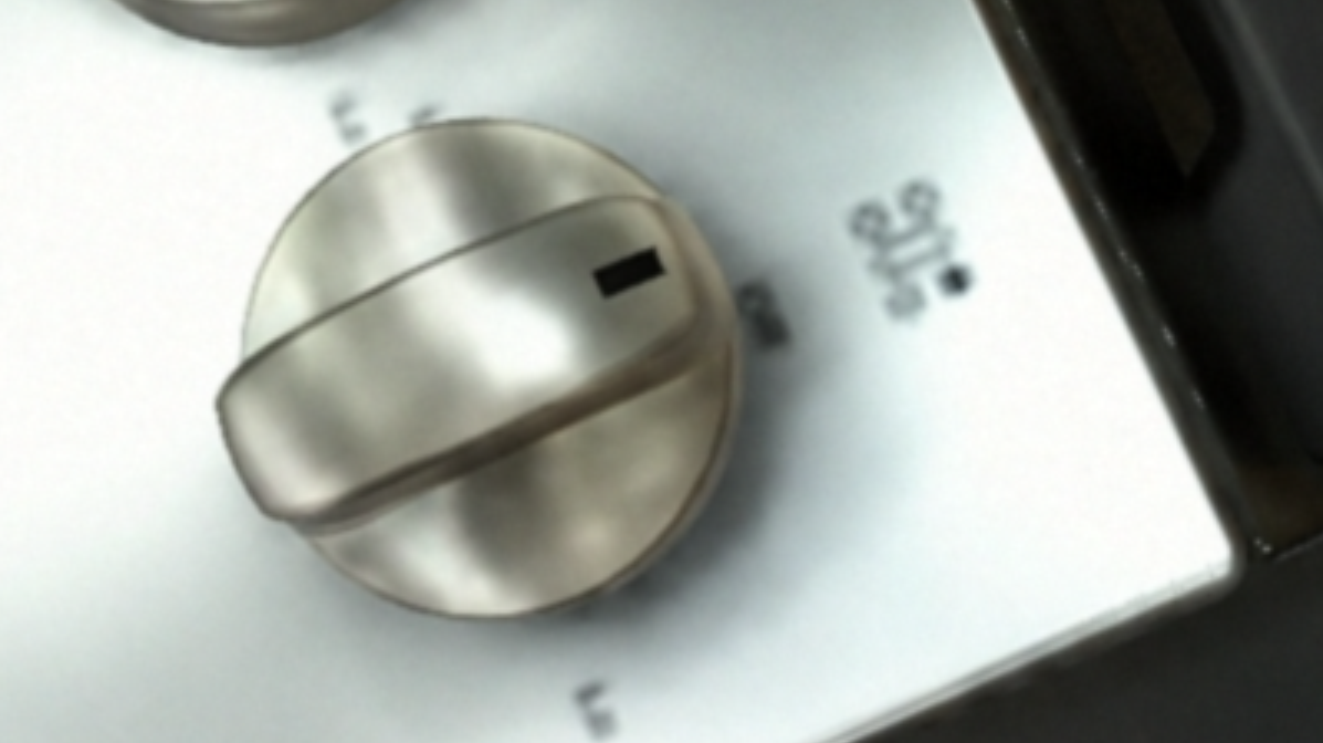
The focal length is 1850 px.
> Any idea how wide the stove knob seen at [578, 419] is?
About 5.0 cm
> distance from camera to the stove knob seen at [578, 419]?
About 17.8 cm
